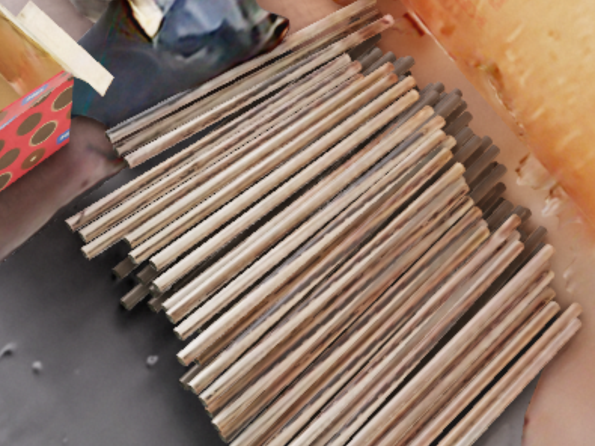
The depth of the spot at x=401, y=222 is 871 millimetres.
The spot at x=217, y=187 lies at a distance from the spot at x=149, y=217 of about 72 millimetres.
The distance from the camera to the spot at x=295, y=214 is 861 millimetres.
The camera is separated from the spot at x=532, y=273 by 928 millimetres.
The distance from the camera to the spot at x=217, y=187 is 891 millimetres.
